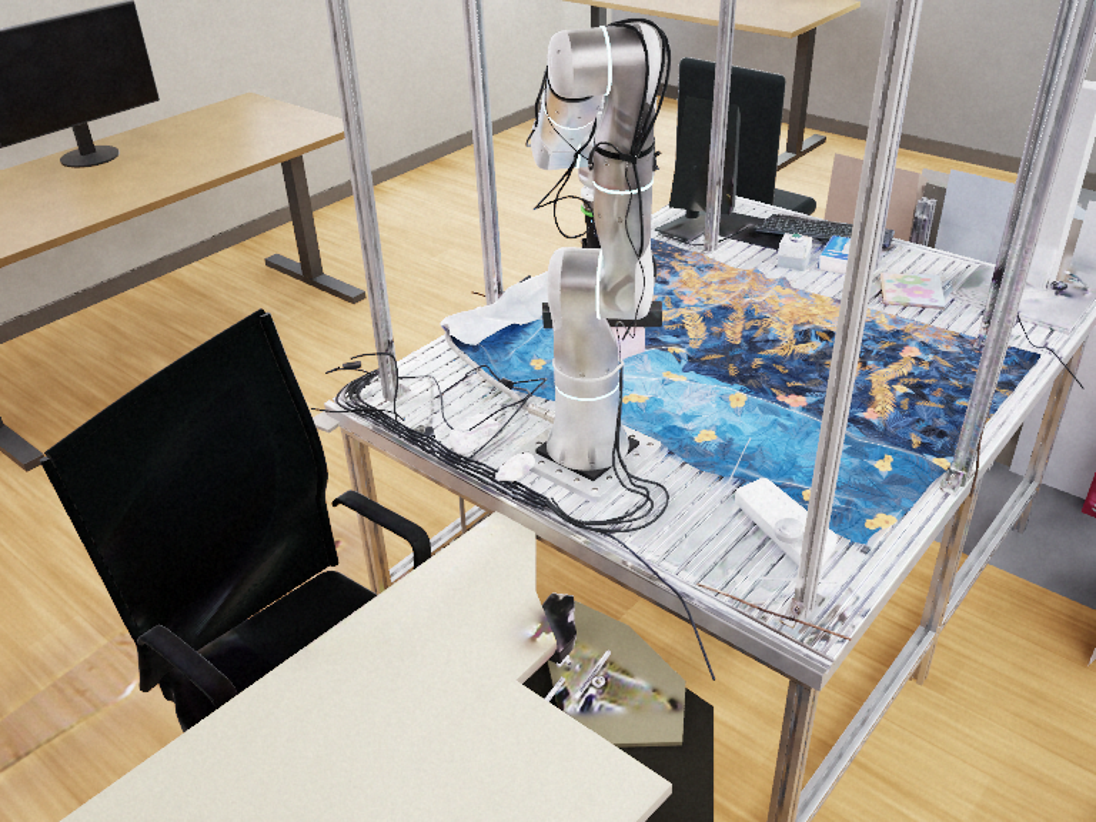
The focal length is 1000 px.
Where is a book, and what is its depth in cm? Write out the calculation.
Location: (914, 296)
Opposite edges: (880, 287), (943, 293)
Span in pixels = sqrt((943 - 880)**2 + (293 - 287)**2) = 63 px
True span ~ 15.0 cm
Depth = focal length * true span / span in pixels = 1000 * 15.0 / 63 = 238.1 cm
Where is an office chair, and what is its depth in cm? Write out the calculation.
Location: (200, 441)
Opposite edges: (98, 574), (328, 474)
Span in pixels = sqrt((328 - 98)**2 + (574 - 474)**2) = 251 px
True span ~ 46.5 cm
Depth = focal length * true span / span in pixels = 1000 * 46.5 / 251 = 185.3 cm
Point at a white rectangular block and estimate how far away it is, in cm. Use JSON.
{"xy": [754, 497], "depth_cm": 185.8}
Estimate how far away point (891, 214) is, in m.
3.000
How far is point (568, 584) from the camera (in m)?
2.771
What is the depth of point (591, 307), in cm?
175.8
